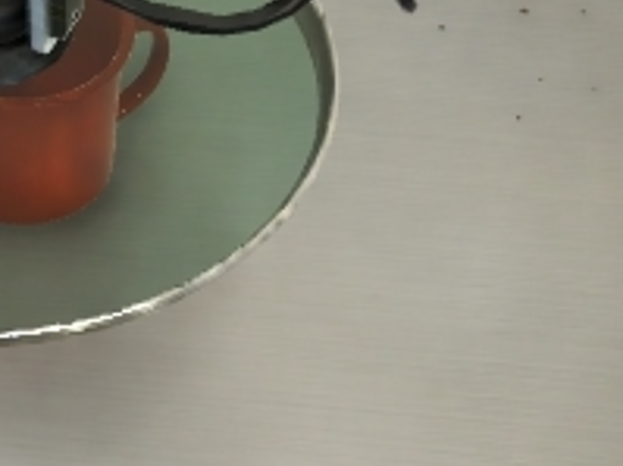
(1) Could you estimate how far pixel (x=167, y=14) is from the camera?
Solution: 21.3 in
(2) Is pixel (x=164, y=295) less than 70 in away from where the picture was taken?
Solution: yes
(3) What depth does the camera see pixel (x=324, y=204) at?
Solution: 37.4 in
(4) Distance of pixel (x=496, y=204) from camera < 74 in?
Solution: yes
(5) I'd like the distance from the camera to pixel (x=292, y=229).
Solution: 37.0 in
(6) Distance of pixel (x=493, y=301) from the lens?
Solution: 36.3 in
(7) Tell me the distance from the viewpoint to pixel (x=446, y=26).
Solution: 40.7 in
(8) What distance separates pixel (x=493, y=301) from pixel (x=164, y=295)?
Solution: 9.8 in
